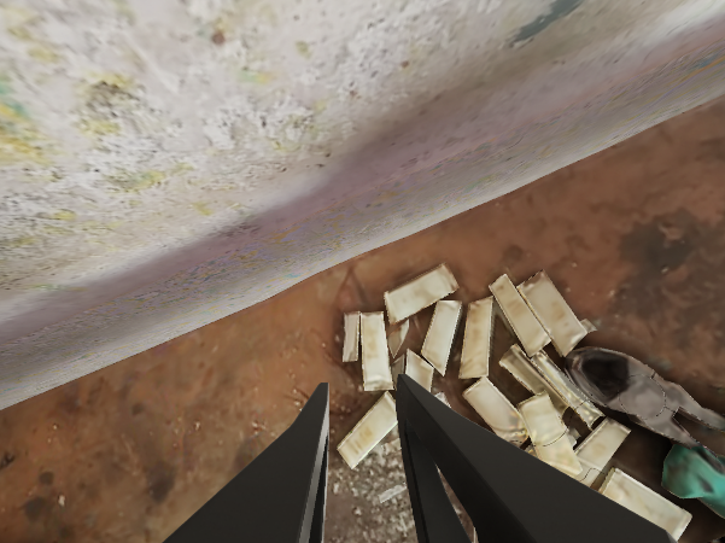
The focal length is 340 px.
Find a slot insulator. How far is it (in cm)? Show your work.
Location: (370, 340)
Edge pixels: (374, 312), (378, 389)
Size in pixels = sqrt((378 - 374)^2 + (389 - 312)^2) = 77 px
Actual size: about 4.0 cm
Distance from the camera = focal length * actual size / size in pixels = 340 * 4.0 / 77 = 17.7 cm
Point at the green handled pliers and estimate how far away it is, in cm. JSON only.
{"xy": [688, 466], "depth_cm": 15.1}
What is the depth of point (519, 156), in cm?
34.7
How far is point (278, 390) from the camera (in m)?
0.19
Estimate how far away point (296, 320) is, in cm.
19.7
